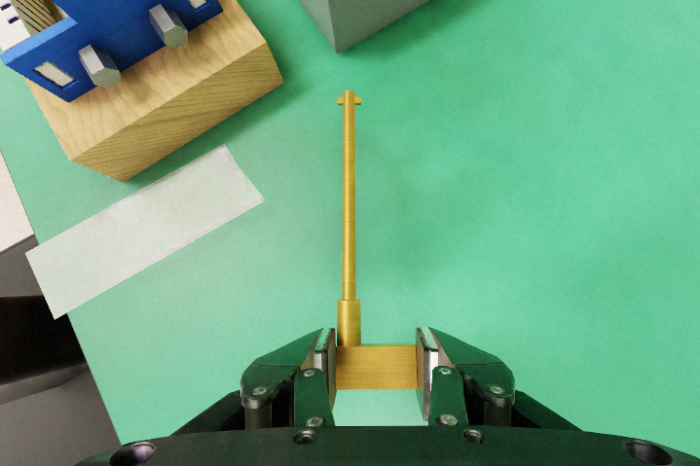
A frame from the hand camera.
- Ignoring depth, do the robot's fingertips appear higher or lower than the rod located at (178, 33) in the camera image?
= Lower.
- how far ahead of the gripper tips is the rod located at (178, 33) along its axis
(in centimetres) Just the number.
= 3.6
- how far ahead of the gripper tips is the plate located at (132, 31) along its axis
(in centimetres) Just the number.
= 3.8
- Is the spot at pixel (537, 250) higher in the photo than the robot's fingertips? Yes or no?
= Yes.
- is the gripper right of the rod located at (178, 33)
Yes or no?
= Yes.
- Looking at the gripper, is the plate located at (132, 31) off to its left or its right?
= left
